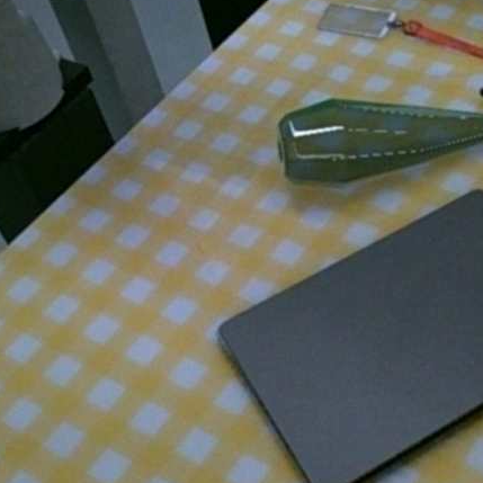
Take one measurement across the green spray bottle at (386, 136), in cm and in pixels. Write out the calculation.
Physical size ≈ 7.8 cm
Opposite edges: (375, 101), (398, 172)
Size in the image = √((398 − 375)² + (172 − 101)²) = 75 px
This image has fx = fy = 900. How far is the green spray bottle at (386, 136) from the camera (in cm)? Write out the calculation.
Depth = focal length × physical size ÷ size in the image = 900 × 7.8 ÷ 75 = 93.6 cm
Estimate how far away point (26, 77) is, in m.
1.065
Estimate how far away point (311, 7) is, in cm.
121.5
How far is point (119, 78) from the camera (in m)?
1.364
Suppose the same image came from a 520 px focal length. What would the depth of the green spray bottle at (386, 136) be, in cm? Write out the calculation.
Depth = focal length × physical size ÷ size in the image = 520 × 7.8 ÷ 75 = 54.1 cm
